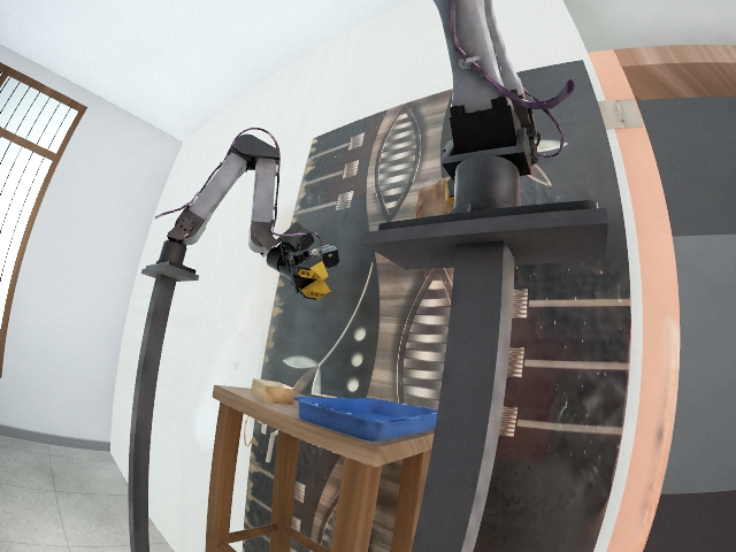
lens-to-wooden sanding block at pixel (273, 389) distance (cm) = 58.0
camera-nearest of the blue plastic tray at pixel (376, 428) and the spot at pixel (505, 457) = blue plastic tray at pixel (376, 428)
the spot at pixel (225, 186) camera depth (cm) = 78.4
closer to viewer the spot at pixel (374, 400) vs the spot at pixel (250, 138) = spot at pixel (374, 400)
deeper object, the spot at pixel (322, 353) vs the spot at pixel (231, 401) = spot at pixel (322, 353)
the spot at pixel (140, 414) depth value (cm) = 60.6
